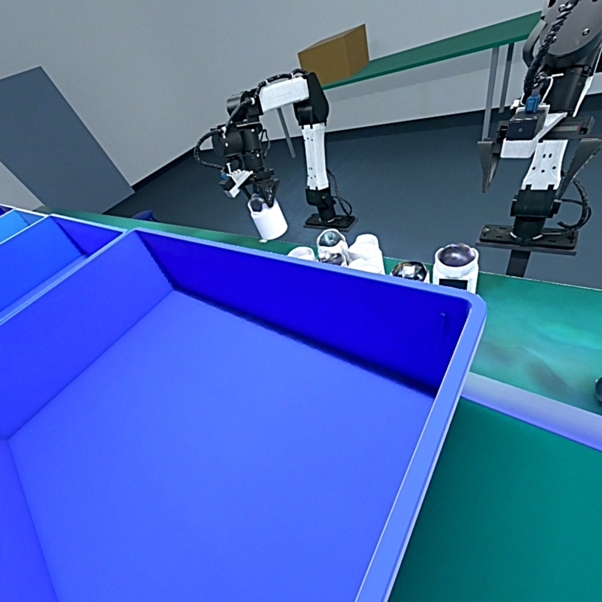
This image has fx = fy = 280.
The depth gap between point [284, 548] and the farther white housing at [277, 226] is 62.9 centimetres.
Point [585, 23] appears at a camera distance of 29.3 centimetres.
The image puts point [213, 392] at a depth of 40.4 centimetres.
The distance from the white housing at [277, 226] to point [284, 548] is 78.3 centimetres.
When point [322, 99] and point [304, 471] are compared by distance to the camera, the closer is point [304, 471].
Point [256, 431] and point [189, 411] are 11.3 centimetres apart.
The image puts point [256, 431] at a depth of 34.4 centimetres.
The camera depth at point [189, 411] is 39.5 centimetres.
